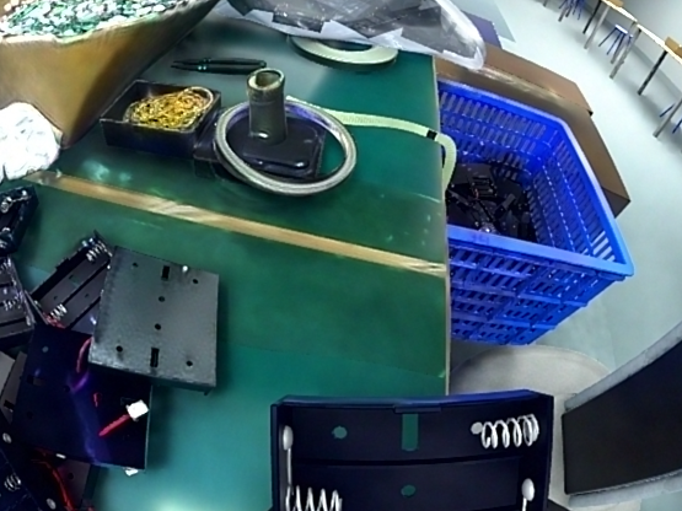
**Question:** The battery holder seen at 182,326: still ahead of the fingertips after they advance 3.5 centimeters in the direction they face? Answer yes or no.
**Answer:** yes

**Question:** Would the tool's pointing direction hit within 4 centimeters of the battery holder seen at 182,326? Answer yes or no.
**Answer:** no

